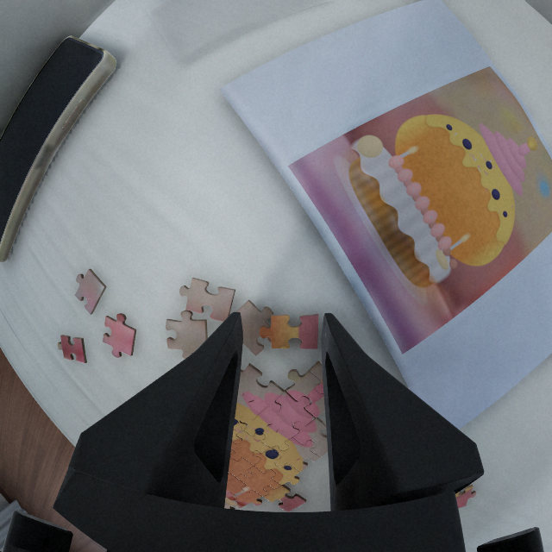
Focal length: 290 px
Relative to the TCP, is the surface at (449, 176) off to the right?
yes
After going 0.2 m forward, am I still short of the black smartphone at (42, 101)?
no
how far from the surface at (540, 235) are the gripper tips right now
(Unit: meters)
0.142
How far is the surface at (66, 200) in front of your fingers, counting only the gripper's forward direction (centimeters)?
5.2
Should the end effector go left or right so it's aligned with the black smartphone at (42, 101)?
left
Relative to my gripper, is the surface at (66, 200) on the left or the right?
left
